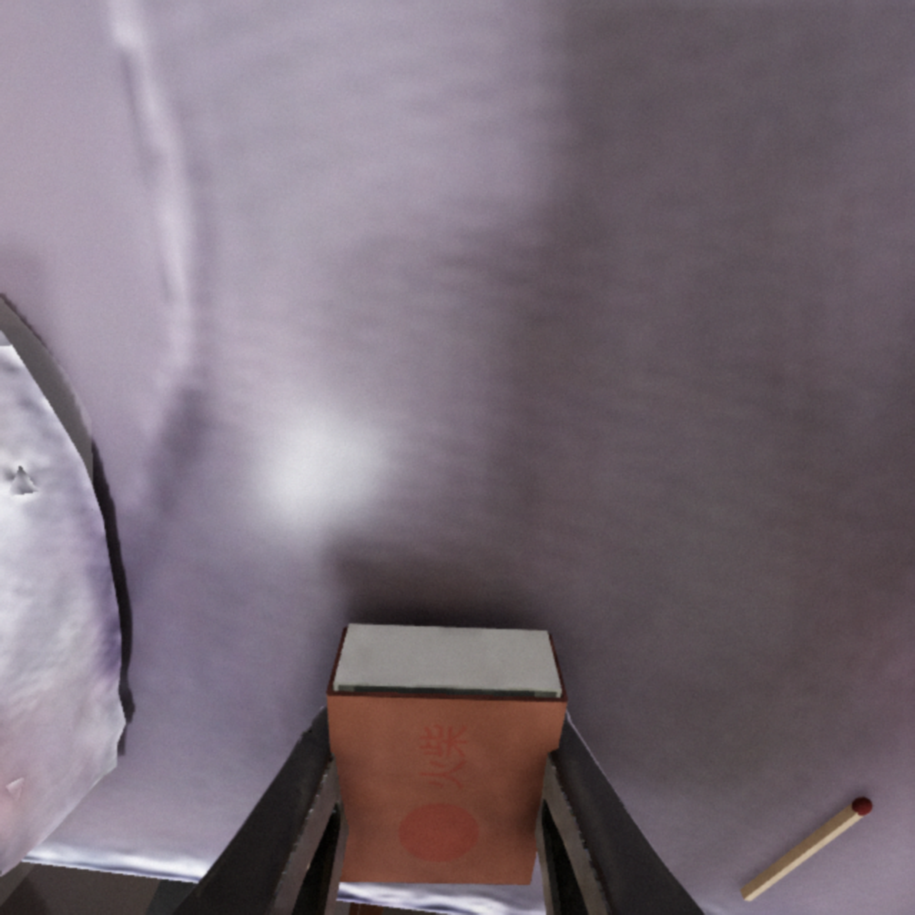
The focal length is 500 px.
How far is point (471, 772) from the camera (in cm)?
7.9
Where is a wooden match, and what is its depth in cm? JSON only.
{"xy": [797, 854], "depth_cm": 11.8}
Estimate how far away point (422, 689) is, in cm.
8.8
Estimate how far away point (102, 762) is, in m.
0.101
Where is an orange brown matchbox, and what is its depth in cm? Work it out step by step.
Position in the image: (419, 787)
Edges: (331, 752), (545, 757)
Size in pixels = sqrt((545 - 331)**2 + (757 - 752)**2) = 214 px
True size ~ 3.3 cm
Depth = focal length * true size / size in pixels = 500 * 3.3 / 214 = 7.7 cm
